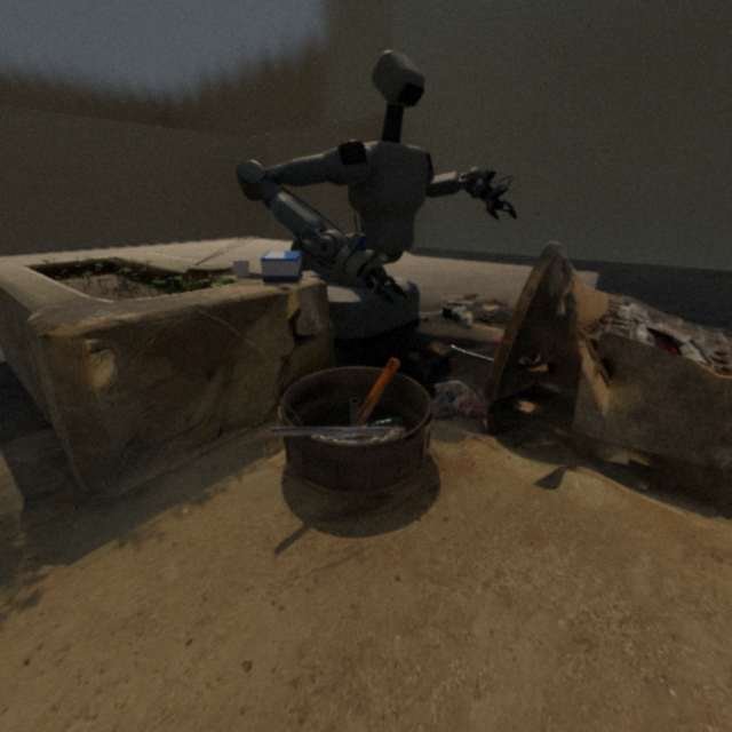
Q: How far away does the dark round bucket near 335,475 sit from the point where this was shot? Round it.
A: Roughly 83 centimeters
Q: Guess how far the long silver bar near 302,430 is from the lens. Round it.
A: Roughly 80 centimeters
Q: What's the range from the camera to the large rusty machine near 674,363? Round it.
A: Roughly 91 centimeters
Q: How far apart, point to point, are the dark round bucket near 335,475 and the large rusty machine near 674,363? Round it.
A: Roughly 81 centimeters
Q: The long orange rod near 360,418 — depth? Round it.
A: Roughly 101 centimeters
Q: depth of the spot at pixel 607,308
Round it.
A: Roughly 107 centimeters
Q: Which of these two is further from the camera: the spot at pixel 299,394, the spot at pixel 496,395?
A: The spot at pixel 496,395
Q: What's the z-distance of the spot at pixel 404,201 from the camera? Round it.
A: Roughly 150 centimeters
